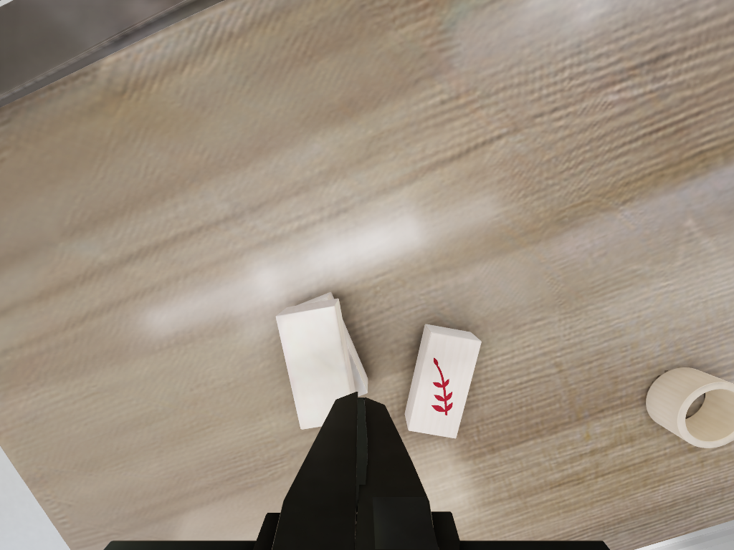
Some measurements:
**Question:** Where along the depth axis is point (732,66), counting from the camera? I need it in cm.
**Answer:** 12.3 cm

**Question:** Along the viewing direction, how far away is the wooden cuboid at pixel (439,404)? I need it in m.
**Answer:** 0.134 m

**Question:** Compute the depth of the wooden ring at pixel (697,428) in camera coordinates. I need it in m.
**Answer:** 0.144 m

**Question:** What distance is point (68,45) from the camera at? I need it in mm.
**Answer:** 119 mm

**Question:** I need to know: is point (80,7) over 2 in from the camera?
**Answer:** Yes

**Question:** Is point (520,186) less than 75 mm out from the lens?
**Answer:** No

